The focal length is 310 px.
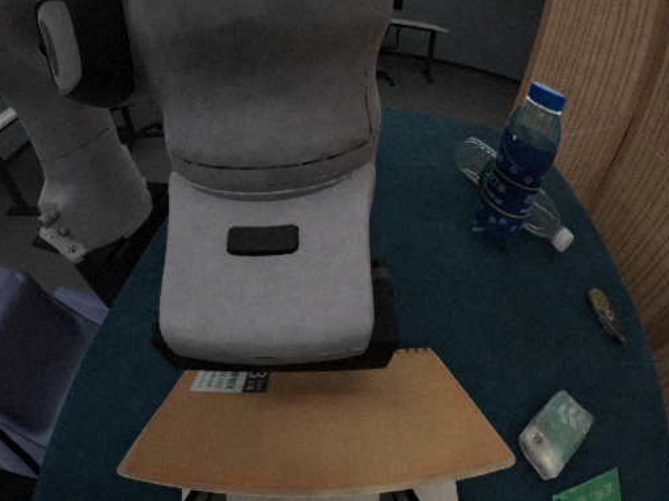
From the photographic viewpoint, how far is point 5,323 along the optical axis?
0.773 feet

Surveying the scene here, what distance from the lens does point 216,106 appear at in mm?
77

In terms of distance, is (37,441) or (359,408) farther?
(37,441)

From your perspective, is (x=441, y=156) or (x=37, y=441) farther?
(x=441, y=156)

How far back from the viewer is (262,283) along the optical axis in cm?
8.4

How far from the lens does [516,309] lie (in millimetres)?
311

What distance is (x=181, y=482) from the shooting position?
0.107m

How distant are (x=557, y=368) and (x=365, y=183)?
1.024 feet

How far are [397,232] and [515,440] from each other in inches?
10.59

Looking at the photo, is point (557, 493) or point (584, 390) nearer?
point (557, 493)

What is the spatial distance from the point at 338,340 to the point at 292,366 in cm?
4.2

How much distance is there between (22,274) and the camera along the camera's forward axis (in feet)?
0.914

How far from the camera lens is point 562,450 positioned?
0.184 metres

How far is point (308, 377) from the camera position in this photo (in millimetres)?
219

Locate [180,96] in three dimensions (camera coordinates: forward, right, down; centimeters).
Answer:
(7.9, -4.5, -4.8)

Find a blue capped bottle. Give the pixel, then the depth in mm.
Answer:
[506, 181], 316 mm

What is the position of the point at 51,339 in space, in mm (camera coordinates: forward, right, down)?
(322, -429, 128)

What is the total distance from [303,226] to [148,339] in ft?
0.844
